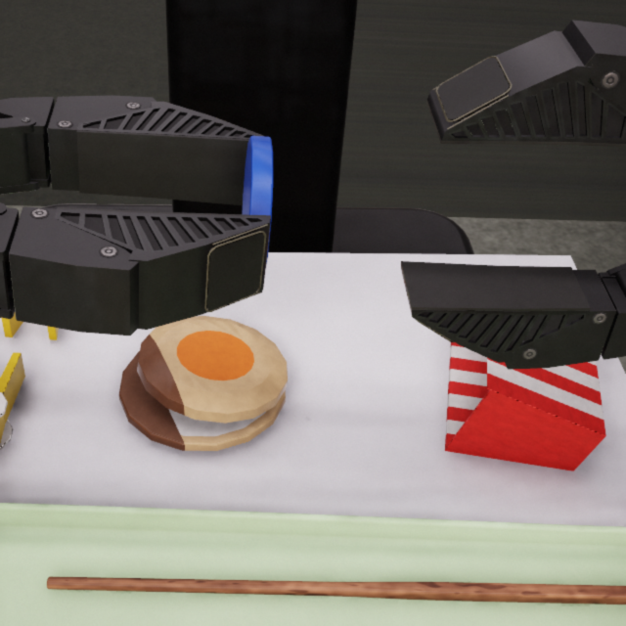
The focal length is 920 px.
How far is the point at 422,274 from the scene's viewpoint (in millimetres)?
332

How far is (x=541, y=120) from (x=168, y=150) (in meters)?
0.127

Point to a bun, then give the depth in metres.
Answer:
[183,375], 0.455 metres

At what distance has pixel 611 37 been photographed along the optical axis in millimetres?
274

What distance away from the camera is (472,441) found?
1.510 feet

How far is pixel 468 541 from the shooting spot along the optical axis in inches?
16.58

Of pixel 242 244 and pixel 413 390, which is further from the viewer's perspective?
pixel 413 390

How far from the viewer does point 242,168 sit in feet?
1.067

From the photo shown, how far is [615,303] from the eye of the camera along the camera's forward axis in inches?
13.04

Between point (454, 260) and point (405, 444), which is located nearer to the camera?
point (405, 444)

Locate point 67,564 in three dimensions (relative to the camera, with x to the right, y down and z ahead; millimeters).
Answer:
(-106, 109, 397)

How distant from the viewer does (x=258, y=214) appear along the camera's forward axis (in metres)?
0.286

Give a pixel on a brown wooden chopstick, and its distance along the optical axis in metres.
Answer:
(617, 596), 0.397 metres

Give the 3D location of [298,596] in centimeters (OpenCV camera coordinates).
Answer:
(-0.6, 12.2, 39.3)

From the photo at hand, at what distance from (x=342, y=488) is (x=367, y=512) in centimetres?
1.8

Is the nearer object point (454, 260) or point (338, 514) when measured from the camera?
point (338, 514)

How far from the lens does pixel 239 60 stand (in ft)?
2.403

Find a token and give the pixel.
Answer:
(259, 165)

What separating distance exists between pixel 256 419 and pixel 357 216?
745mm

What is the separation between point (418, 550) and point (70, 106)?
0.798 ft
